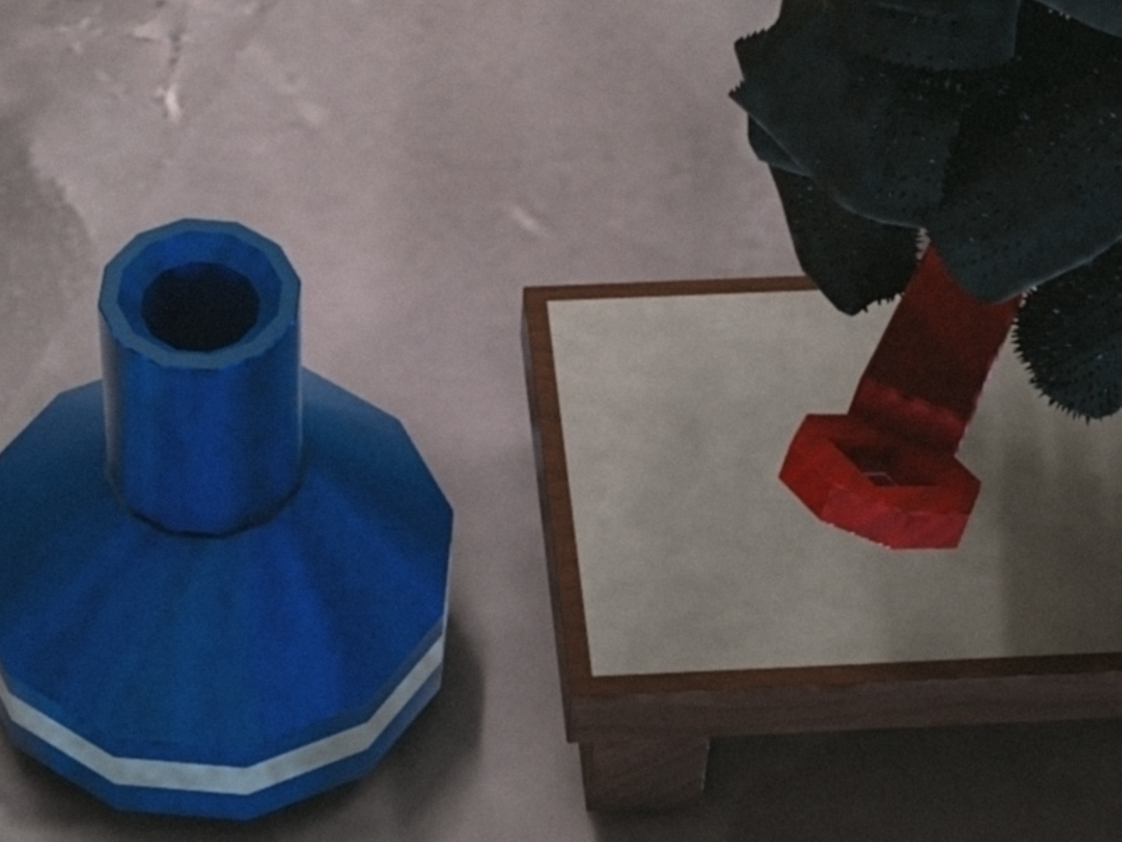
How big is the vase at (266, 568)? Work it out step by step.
Actual span ≈ 8.5 cm
Endpoints: (28, 424), (440, 673)
Apparent span = √((440 - 28)² + (673 - 424)²) = 481 px
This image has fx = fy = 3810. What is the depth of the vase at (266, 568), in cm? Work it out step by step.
Distance from the camera = focal length × actual span / apparent span = 3810 × 8.5 / 481 = 67.3 cm
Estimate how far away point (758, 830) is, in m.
0.662
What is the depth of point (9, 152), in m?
0.762
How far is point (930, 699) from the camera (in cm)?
63.8
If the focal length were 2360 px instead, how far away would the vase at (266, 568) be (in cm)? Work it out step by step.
Distance from the camera = focal length × actual span / apparent span = 2360 × 8.5 / 481 = 41.7 cm
